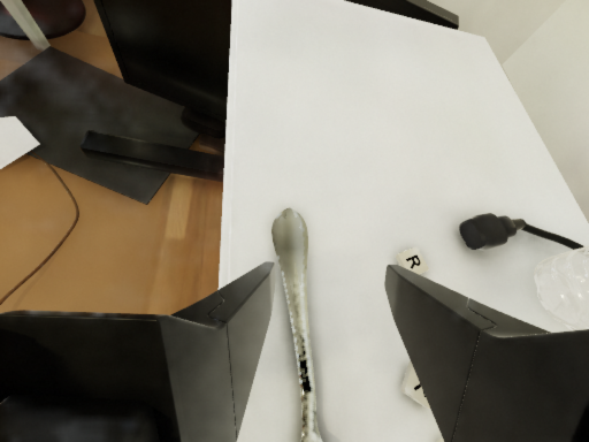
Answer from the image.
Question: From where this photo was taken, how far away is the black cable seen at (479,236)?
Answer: Depth: 20.7 centimeters.

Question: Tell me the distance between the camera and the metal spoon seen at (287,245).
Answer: The camera is 18.0 centimeters from the metal spoon seen at (287,245).

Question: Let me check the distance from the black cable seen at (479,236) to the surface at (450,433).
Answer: Roughly 17.9 centimeters.

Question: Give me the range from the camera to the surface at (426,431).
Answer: That's 15.7 centimeters.

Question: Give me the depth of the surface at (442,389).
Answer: The camera is 7.0 centimeters from the surface at (442,389).

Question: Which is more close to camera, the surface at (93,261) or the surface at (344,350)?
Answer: The surface at (344,350) is closer to the camera.

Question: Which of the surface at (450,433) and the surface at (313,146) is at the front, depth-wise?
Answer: Pretty sure it's the surface at (450,433).

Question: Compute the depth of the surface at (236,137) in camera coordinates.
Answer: It's roughly 21.2 centimeters from the lens.

